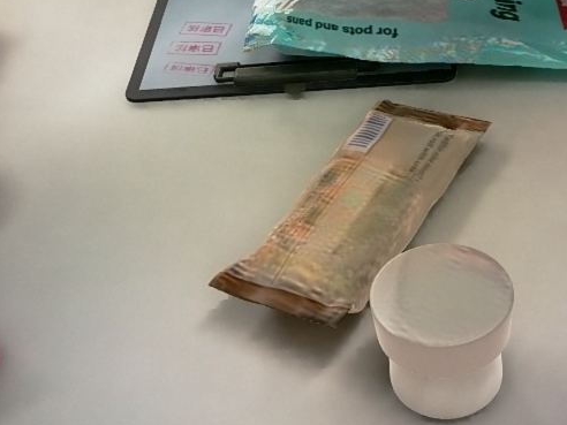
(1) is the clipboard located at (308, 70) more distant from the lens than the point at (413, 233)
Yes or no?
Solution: yes
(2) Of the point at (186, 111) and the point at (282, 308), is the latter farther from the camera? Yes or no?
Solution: no
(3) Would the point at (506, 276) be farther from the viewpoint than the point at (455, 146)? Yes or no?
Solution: no
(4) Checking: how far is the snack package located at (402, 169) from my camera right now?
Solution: approximately 19.8 inches
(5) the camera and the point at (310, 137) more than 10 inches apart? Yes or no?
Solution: yes
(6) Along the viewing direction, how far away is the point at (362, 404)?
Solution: approximately 17.1 inches
